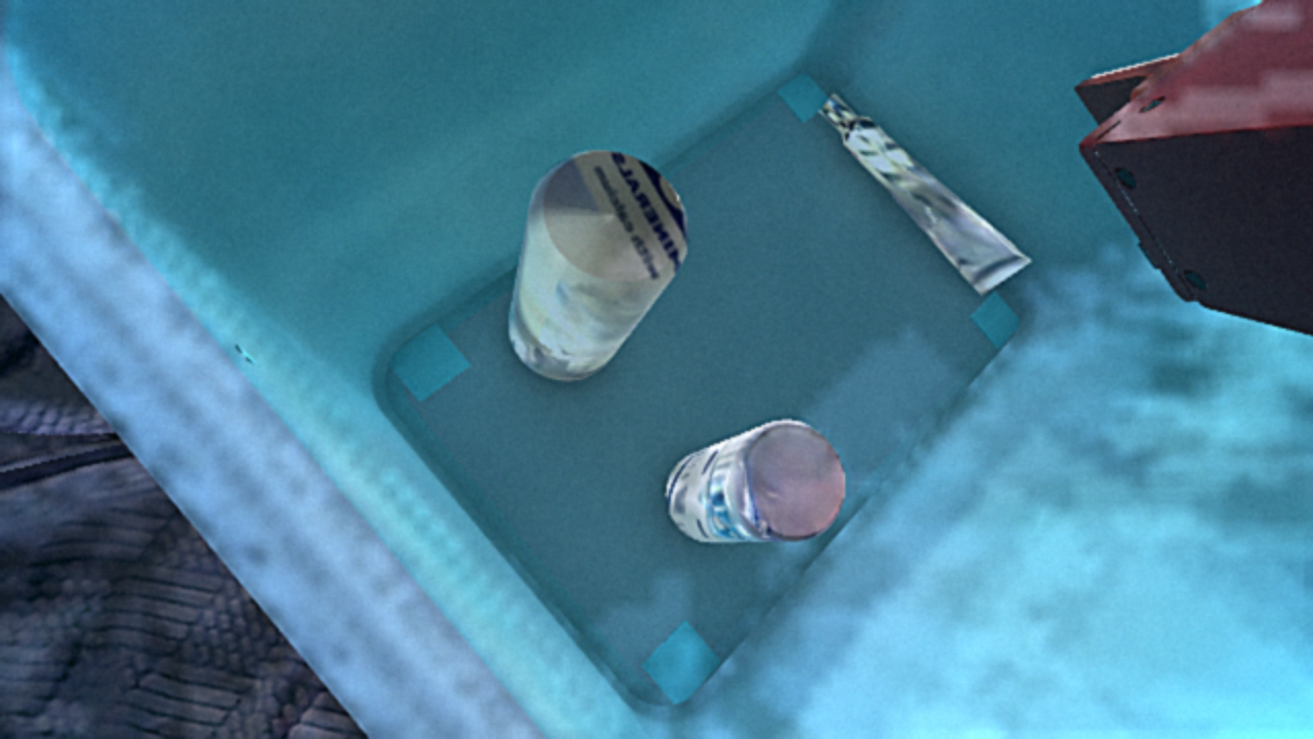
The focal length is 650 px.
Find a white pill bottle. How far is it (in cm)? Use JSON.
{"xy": [581, 214], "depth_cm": 16.2}
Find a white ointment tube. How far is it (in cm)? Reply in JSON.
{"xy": [934, 216], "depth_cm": 29.8}
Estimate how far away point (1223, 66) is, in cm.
11.2
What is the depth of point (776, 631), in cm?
23.7
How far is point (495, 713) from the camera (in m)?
0.07
